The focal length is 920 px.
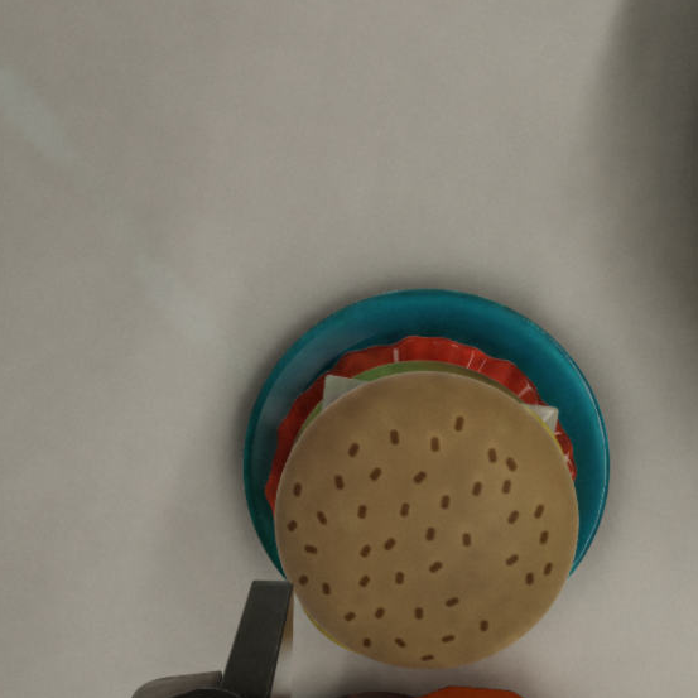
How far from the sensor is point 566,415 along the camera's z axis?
0.799 feet

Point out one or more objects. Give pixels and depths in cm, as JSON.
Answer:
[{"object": "toy hamburger", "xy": [441, 456], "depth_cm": 18.8}]

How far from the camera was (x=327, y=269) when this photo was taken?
251 mm

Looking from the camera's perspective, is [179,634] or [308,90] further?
[179,634]

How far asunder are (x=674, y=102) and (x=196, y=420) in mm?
155

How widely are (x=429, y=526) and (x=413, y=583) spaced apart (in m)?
0.013

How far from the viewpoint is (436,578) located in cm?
18.9

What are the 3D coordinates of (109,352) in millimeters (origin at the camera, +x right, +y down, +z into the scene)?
(-67, 1, 258)

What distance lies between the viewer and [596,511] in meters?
0.245

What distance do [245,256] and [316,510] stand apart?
86mm

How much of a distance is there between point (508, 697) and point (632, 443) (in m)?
0.077

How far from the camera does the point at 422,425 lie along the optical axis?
189 millimetres

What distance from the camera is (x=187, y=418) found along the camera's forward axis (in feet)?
0.852

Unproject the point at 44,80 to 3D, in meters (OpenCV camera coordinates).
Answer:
(-0.081, -0.072, 0.248)

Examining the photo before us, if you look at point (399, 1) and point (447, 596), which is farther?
point (399, 1)

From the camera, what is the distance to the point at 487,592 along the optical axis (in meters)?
0.190

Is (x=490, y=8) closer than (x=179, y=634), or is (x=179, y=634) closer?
(x=490, y=8)

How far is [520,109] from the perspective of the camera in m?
0.242
